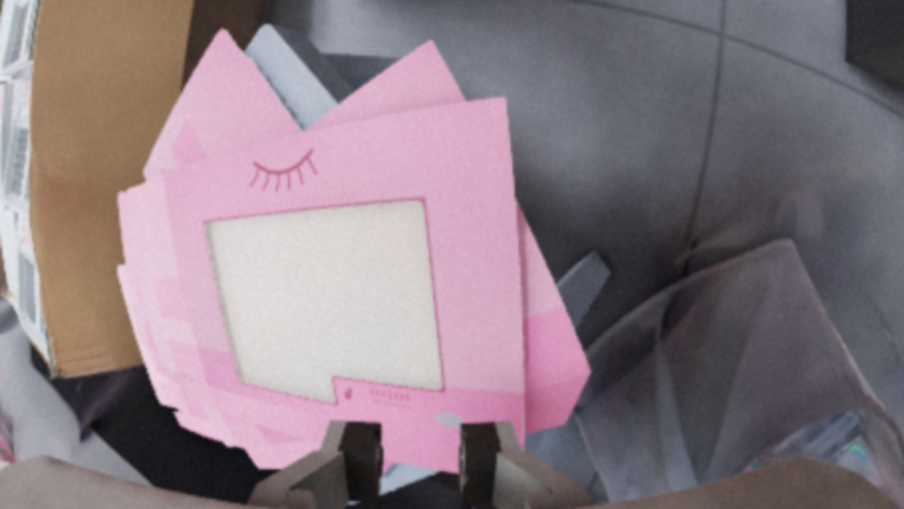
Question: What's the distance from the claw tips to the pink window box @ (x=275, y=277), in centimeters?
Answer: Something like 14.6 cm.

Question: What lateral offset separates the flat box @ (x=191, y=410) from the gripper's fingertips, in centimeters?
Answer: 22.5 cm left, more or less.

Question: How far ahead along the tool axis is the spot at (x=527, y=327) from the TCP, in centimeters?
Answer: 6.8 cm ahead.

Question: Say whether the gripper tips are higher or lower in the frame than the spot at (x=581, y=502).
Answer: In the frame, the gripper tips appear higher than the spot at (x=581, y=502).

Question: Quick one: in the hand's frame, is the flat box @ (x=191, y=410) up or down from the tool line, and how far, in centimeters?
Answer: Move 14.0 cm down.

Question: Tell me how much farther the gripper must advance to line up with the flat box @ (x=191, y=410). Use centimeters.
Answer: Approx. 21.7 cm.

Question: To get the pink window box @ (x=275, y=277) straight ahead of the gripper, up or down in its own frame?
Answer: The gripper should go up.

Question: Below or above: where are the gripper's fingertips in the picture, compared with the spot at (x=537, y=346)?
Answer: The gripper's fingertips appear below the spot at (x=537, y=346) in the picture.

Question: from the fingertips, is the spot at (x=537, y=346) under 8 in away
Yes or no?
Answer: yes

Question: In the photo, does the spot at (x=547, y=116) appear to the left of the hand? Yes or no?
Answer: no

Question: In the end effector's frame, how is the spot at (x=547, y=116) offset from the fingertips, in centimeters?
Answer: Move 13.4 cm right, 13.9 cm up and 34.8 cm forward.

